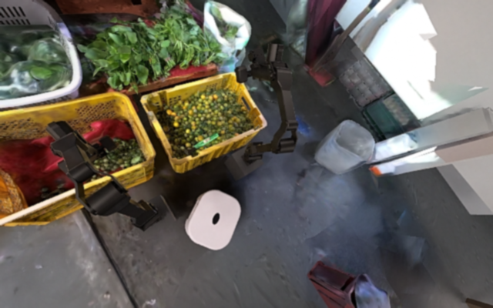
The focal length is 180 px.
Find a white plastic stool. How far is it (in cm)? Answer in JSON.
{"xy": [201, 227], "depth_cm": 82.8}
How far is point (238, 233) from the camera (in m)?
1.07
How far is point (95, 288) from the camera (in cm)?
79.6
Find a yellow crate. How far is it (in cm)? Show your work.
Pixel: (239, 137)
Edge pixels: (157, 137), (249, 95)
Apparent size = √((249 - 157)² + (137 - 95)²) = 101 px
True size ≈ 52.9 cm
Distance from the camera = focal length · true size / apparent size = 180 · 52.9 / 101 = 94.3 cm
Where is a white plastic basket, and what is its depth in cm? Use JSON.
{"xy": [39, 15], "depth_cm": 71.6}
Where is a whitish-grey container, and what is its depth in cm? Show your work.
Pixel: (350, 140)
Edge pixels: (327, 168), (366, 129)
Apparent size = √((366 - 327)² + (168 - 129)²) = 55 px
True size ≈ 37.1 cm
Distance from the camera = focal length · true size / apparent size = 180 · 37.1 / 55 = 121.4 cm
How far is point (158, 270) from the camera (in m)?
0.90
